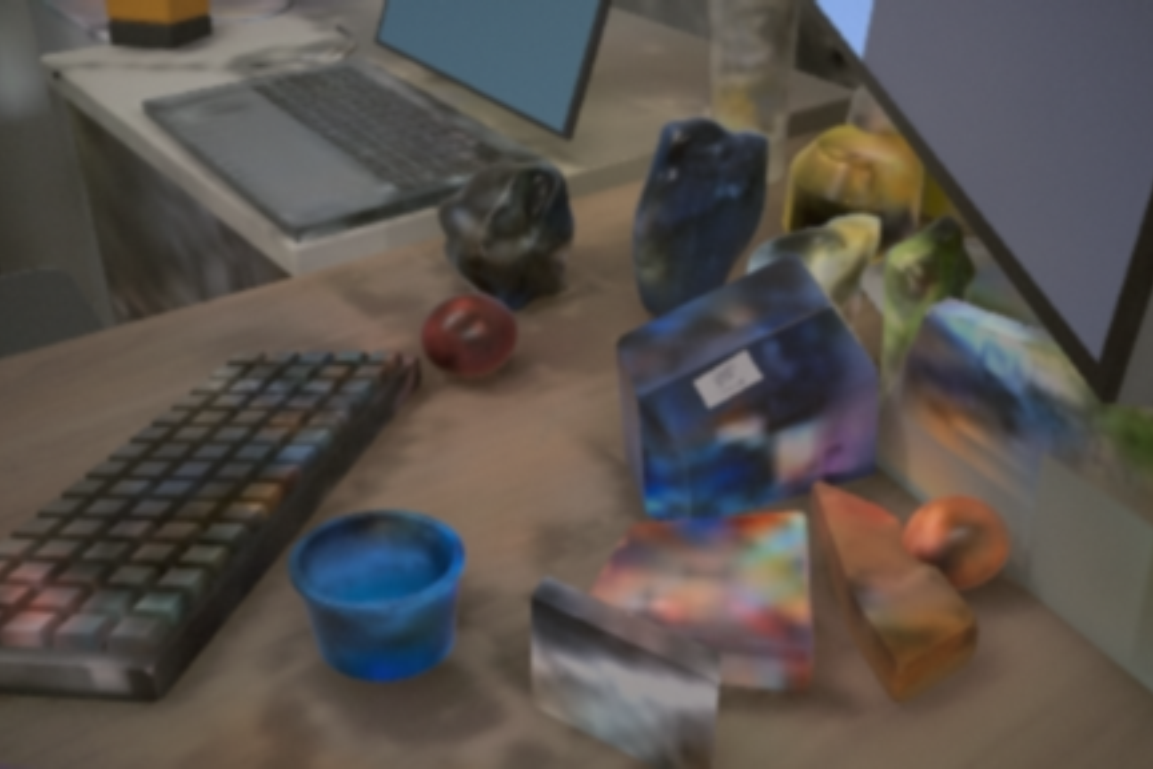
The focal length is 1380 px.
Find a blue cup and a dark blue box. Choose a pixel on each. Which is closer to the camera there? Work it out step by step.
Blue cup: pixel (372, 615), depth ≈ 54.3 cm
Dark blue box: pixel (735, 401), depth ≈ 64.6 cm
Compare the depths: 54.3 < 64.6
Closer to the camera: blue cup
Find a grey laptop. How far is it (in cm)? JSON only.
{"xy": [358, 145], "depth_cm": 114.0}
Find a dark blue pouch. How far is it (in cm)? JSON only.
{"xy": [705, 212], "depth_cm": 82.4}
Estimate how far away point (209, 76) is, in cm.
135.0
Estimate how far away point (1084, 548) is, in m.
0.576
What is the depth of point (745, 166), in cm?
82.8
